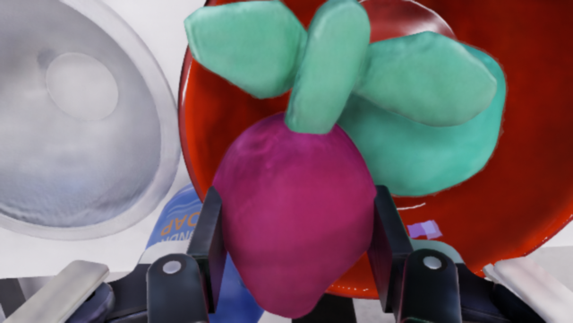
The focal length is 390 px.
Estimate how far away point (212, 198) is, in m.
0.124
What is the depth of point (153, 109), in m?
0.261
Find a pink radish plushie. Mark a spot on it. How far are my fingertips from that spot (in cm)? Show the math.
Where the fingertips would meet: at (296, 206), depth ≈ 14.1 cm
Pink radish plushie: at (317, 187), depth ≈ 11.2 cm
Forward = object depth - fingertip depth = 11.2 - 14.1 = -2.9 cm
Right of the fingertips ≈ 0.5 cm
Down from the fingertips ≈ -0.8 cm
Distance = √(forward² + right² + down²) = √((-2.9)² + 0.5² + (-0.8)²) = 3.0 cm
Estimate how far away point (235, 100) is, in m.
0.162
